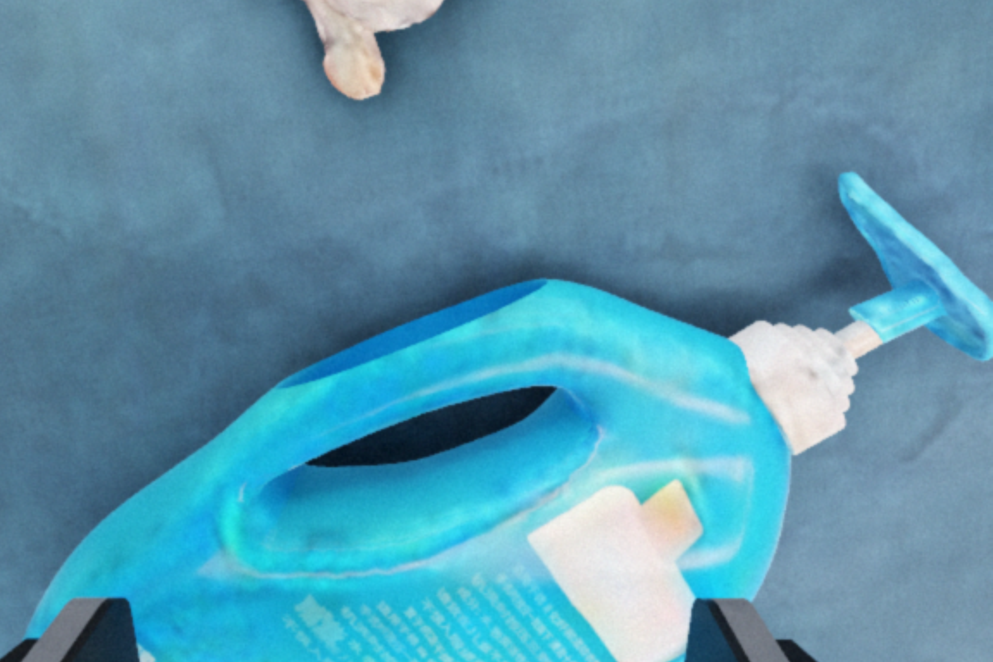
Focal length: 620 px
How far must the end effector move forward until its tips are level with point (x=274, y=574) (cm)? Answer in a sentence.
The forward offset of point (x=274, y=574) from the gripper's fingertips along the gripper's axis is 5.2 cm.

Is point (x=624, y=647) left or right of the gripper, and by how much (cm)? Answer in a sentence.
The arm's lateral step to align the jaws with point (x=624, y=647) is 5.4 cm to the right.

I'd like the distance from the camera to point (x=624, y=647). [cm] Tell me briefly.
The camera sees point (x=624, y=647) at a depth of 16.6 cm.

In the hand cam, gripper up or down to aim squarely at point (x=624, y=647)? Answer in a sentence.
To point straight at point (x=624, y=647), the robot's hand shifts in its camera picture down.

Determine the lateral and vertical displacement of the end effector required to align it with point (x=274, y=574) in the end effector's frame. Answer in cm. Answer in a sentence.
Move the gripper 3.9 cm to the left and 3.7 cm down.

